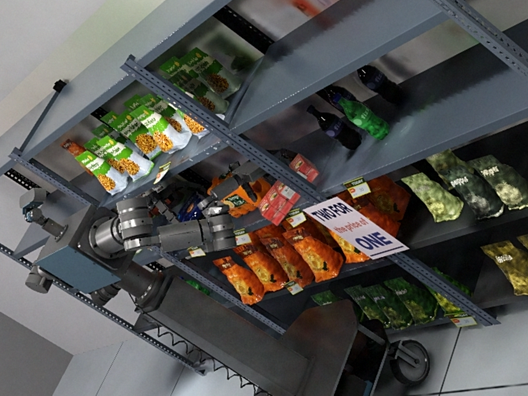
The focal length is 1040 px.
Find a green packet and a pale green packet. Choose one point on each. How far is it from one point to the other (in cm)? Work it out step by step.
Green packet: pixel (425, 303), depth ≈ 396.5 cm
Pale green packet: pixel (434, 196), depth ≈ 339.8 cm
Gap in the image plane ≈ 46.4 cm
Depth gap = 396.5 − 339.8 = 56.7 cm
Straight-line distance = √(gap in the image plane² + depth gap²) = √(46.4² + 56.7²) = 73.3 cm
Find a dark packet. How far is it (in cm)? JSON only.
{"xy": [489, 166], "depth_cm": 309.4}
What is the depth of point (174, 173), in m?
3.788
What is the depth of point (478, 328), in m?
3.864
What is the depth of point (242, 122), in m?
3.327
